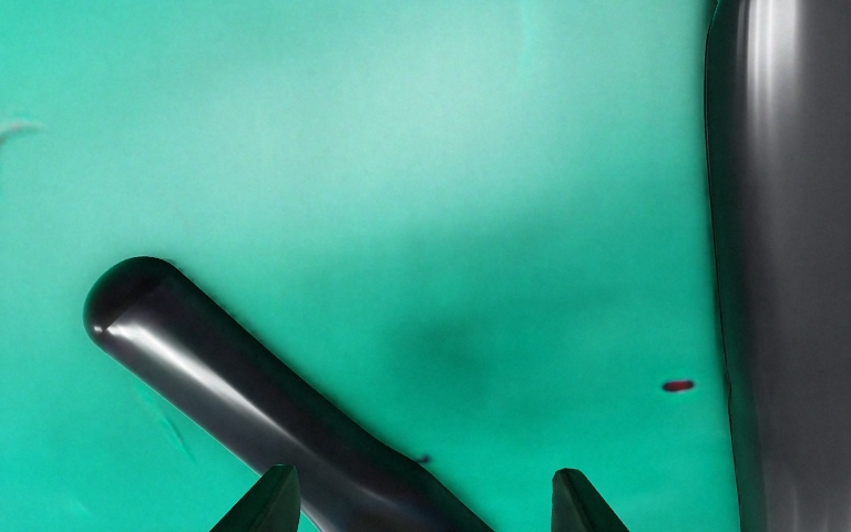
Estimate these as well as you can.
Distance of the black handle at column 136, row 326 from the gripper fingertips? 8.5 centimetres
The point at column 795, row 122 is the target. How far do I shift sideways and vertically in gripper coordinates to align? right: 7.7 centimetres, up: 7.1 centimetres
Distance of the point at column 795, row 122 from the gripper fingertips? 11.0 centimetres
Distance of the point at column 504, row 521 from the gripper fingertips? 9.0 centimetres
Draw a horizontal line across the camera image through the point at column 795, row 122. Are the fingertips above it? no
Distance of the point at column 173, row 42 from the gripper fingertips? 11.6 centimetres
